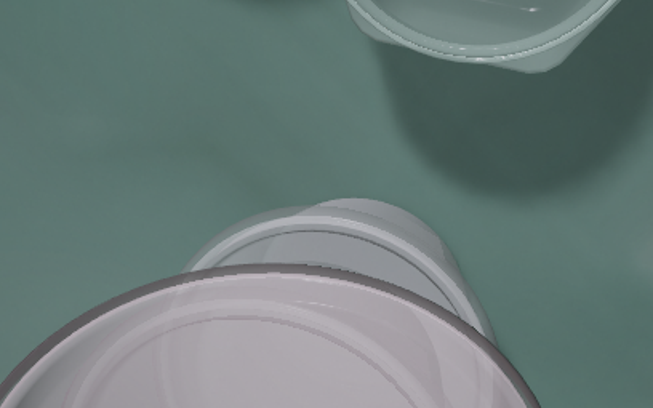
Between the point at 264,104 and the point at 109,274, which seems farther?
the point at 109,274

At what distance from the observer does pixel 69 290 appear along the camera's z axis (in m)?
0.267

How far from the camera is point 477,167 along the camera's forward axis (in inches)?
9.24

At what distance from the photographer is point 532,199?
0.234 m

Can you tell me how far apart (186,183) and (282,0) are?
5.1 centimetres

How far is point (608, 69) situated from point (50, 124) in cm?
13.2

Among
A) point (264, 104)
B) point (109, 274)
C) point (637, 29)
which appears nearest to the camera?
point (637, 29)

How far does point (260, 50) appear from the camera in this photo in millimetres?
237

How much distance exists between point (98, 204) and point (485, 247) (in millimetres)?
95

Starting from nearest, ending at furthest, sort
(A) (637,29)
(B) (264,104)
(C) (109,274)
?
(A) (637,29), (B) (264,104), (C) (109,274)

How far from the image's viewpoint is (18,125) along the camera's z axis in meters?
0.256

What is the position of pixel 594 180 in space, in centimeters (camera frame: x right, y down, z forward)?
(6.0, -0.5, 23.0)

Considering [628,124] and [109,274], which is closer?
[628,124]

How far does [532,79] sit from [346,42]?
42 millimetres

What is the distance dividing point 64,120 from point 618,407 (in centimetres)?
14.9

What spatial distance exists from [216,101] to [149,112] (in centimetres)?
1.7

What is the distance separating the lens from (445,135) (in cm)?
23.4

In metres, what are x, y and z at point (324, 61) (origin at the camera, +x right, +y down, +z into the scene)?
(-0.001, -0.032, 0.235)

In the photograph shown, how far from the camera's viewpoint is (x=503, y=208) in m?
0.236

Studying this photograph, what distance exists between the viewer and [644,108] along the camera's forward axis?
22.3 centimetres

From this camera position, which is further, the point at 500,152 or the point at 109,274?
the point at 109,274

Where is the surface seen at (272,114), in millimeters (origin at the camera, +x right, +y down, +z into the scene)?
(-12, -21, 241)

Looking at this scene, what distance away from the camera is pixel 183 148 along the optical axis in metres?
0.249
